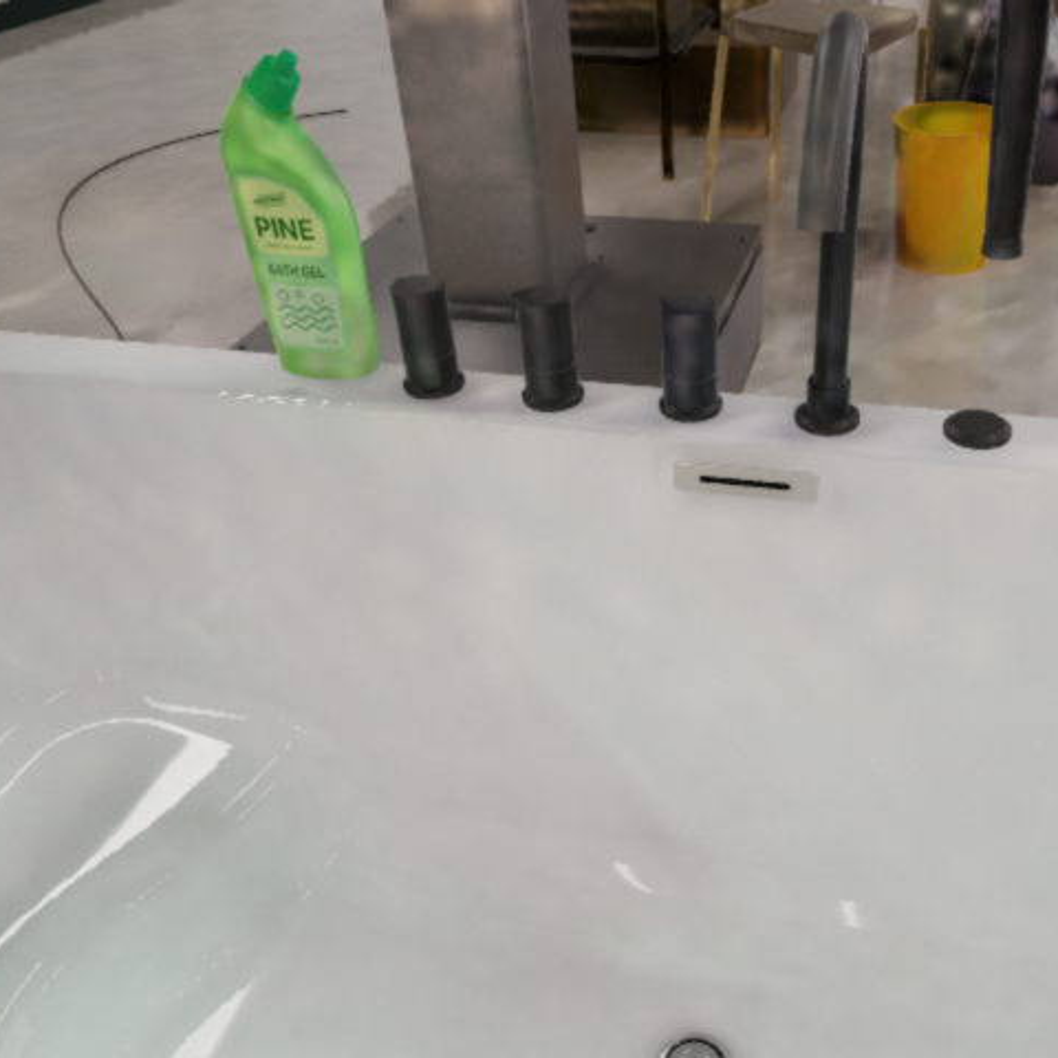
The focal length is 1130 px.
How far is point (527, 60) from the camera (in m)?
1.122
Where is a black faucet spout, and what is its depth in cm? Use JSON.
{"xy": [838, 40], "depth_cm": 53.2}
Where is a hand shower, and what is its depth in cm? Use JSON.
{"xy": [1028, 67], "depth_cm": 62.8}
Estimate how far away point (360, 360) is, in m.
0.861
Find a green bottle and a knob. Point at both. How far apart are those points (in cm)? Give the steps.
Green bottle: at (300, 252), depth ≈ 81.5 cm
Knob: at (419, 298), depth ≈ 79.6 cm
Difference in the image plane ≈ 9.8 cm
Depth difference = 81.5 - 79.6 = 1.9 cm
Straight-line distance = sqrt(difference in the image plane^2 + depth difference^2) = sqrt(9.8^2 + 1.9^2) = 10.0 cm
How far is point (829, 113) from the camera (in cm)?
51.5
